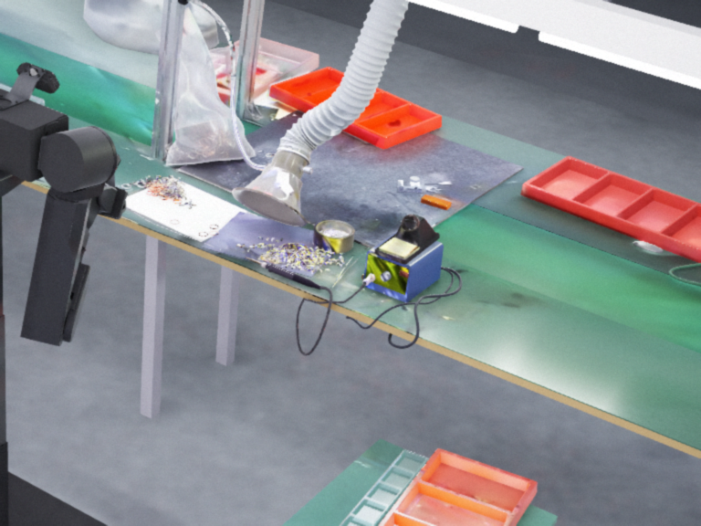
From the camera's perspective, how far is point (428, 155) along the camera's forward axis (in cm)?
463.7

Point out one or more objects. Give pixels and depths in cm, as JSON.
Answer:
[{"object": "iron holder", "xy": [410, 233], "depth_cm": 393.3}, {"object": "white paper sheet", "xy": [216, 215], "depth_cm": 422.0}, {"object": "blue soldering station", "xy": [410, 274], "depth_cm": 387.9}, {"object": "blue mat", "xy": [228, 241], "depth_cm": 410.4}]

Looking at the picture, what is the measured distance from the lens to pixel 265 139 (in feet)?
15.200

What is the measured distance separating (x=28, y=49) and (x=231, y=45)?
1048mm

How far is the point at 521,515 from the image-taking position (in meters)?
3.784

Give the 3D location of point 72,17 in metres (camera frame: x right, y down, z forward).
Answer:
(-0.890, -0.785, 5.326)

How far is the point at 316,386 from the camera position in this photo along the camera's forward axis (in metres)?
5.107

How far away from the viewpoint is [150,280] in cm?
466.5

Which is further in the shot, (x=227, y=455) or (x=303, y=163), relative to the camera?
(x=227, y=455)

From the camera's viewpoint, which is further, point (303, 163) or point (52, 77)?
point (303, 163)

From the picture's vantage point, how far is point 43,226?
3.377 m

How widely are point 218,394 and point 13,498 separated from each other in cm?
104.0

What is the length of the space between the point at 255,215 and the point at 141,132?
557 millimetres

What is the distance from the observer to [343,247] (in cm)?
409.6

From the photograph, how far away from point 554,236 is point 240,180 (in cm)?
83.7

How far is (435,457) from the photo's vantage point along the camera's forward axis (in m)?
3.909

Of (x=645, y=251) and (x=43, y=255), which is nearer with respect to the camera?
(x=43, y=255)

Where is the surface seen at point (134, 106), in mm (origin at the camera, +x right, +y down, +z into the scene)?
(-619, -449, 4770)
